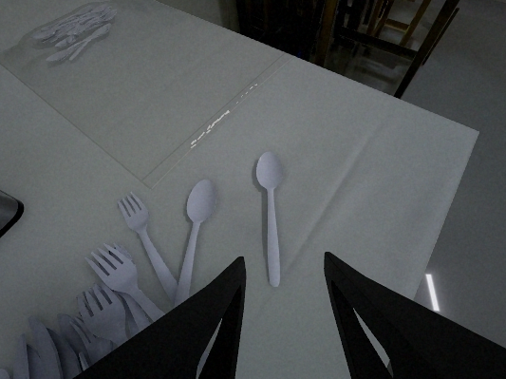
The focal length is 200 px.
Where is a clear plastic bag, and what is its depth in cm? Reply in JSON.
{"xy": [165, 57], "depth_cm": 34.4}
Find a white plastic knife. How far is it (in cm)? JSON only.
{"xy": [43, 342], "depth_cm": 16.9}
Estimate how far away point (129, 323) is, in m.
0.17
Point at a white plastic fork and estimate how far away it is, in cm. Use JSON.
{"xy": [101, 326], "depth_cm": 15.8}
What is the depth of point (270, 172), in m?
0.24
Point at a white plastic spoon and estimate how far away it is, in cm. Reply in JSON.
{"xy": [270, 173], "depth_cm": 24.0}
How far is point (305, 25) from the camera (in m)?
1.25
